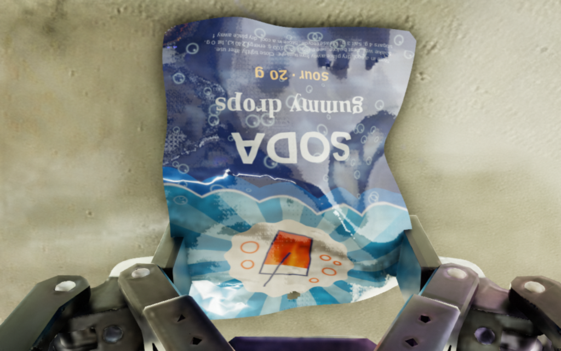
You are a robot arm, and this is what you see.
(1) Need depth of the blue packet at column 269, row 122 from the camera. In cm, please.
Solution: 14.7 centimetres
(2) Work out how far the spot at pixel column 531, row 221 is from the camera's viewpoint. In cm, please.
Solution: 20.6 centimetres
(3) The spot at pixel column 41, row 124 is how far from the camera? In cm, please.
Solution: 17.2 centimetres
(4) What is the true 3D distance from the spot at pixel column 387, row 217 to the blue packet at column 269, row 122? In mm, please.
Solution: 51 millimetres
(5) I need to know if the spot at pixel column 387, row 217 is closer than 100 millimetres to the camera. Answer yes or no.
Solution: no
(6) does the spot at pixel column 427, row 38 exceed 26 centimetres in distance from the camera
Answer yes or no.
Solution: no
